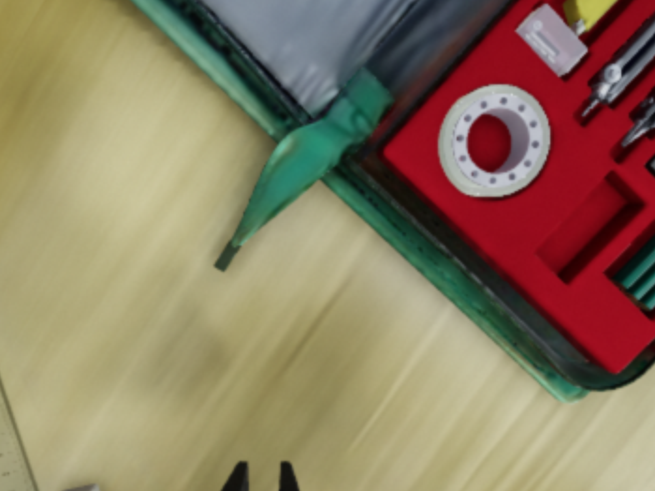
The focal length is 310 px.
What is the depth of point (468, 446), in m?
0.16
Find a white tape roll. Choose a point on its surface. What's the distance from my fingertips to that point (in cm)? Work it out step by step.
Where the fingertips would meet: pixel (264, 476), depth ≈ 9.9 cm
White tape roll: pixel (485, 102), depth ≈ 12.2 cm
Forward = object depth − fingertip depth = 12.2 − 9.9 = 2.3 cm
Right of the fingertips ≈ 8.6 cm
Down from the fingertips ≈ -13.0 cm
Distance = √(forward² + right² + down²) = √(2.3² + 8.6² + (-13.0)²) = 15.8 cm
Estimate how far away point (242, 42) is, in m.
0.12
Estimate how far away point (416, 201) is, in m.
0.14
